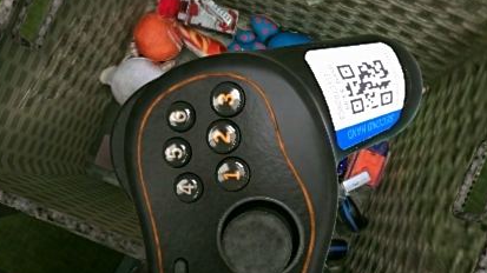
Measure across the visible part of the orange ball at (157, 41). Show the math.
True span ≈ 8.0 cm
Edges: (144, 16), (167, 59)
Span in the image = sqrt((167 - 144)^2 + (59 - 16)^2) = 49 px
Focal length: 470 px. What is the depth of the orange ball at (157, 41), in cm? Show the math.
Depth = focal length * true span / span in the image = 470 * 8.0 / 49 = 76.7 cm
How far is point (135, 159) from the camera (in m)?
0.127
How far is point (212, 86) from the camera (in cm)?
12.0
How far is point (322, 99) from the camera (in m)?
0.123
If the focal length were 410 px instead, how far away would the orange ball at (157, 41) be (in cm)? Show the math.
Depth = focal length * true span / span in the image = 410 * 8.0 / 49 = 66.9 cm
